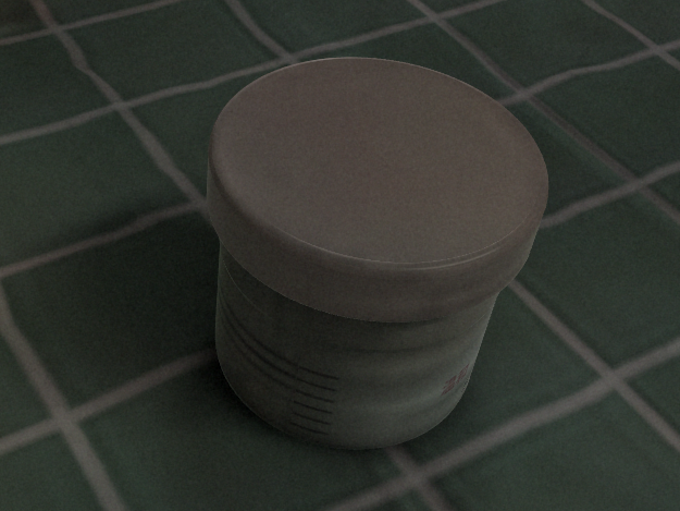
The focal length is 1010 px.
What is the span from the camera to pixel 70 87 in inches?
9.53

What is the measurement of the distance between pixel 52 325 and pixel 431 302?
0.08m

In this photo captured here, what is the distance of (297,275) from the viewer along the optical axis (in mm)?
145

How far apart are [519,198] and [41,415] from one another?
0.09m

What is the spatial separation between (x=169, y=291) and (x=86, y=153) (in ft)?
0.15

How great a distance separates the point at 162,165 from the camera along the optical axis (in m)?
0.23

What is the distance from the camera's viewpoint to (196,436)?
174 millimetres

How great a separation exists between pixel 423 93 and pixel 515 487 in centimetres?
6.9

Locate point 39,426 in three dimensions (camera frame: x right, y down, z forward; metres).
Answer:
(-0.052, 0.030, 0.172)

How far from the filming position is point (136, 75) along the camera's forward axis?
0.816 ft

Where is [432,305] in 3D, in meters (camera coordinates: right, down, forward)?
(0.013, 0.007, 0.147)

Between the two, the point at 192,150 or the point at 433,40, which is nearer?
the point at 192,150

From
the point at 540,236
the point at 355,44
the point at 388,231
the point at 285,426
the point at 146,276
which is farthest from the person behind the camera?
the point at 355,44

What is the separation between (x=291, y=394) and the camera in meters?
0.17

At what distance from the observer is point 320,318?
0.501 ft

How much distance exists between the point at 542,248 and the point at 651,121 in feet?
0.20

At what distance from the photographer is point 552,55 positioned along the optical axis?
10.94 inches

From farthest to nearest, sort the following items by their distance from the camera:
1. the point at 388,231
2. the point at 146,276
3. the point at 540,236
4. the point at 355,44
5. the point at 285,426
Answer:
the point at 355,44 → the point at 540,236 → the point at 146,276 → the point at 285,426 → the point at 388,231

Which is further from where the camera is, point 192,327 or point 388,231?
point 192,327

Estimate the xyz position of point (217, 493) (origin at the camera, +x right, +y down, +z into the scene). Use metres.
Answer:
(-0.020, 0.039, 0.166)

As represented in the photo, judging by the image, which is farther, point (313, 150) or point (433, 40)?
point (433, 40)

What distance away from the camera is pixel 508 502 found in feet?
0.57

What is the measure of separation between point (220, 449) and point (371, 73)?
0.07m
